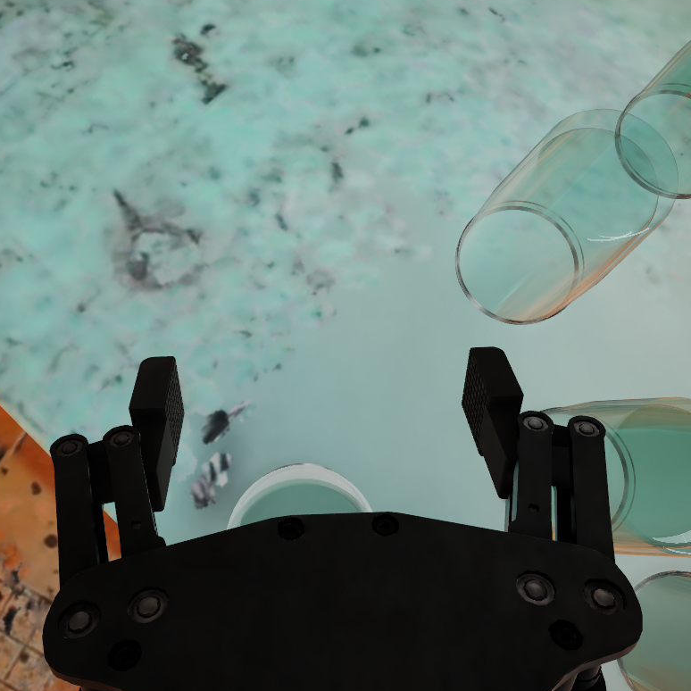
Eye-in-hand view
Query: Distance of pixel (406, 578) from the lens (m)? Tell me briefly.
Result: About 0.109 meters from the camera.
Query: what is distance of pixel (260, 525) to the camera
Answer in m. Tell me briefly.
Result: Depth: 0.116 meters.
Query: Which is closer to the camera if you compare the glass near (564, 185) and pixel (315, 654)? Answer in a sentence.
Result: Pixel (315, 654) is nearer.
